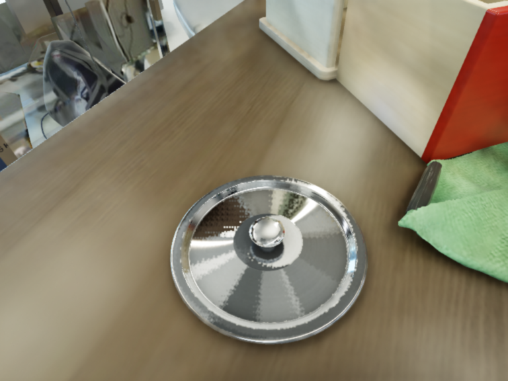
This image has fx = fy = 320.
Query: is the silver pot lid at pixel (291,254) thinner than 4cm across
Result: no
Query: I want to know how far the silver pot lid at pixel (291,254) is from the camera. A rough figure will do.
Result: about 16cm
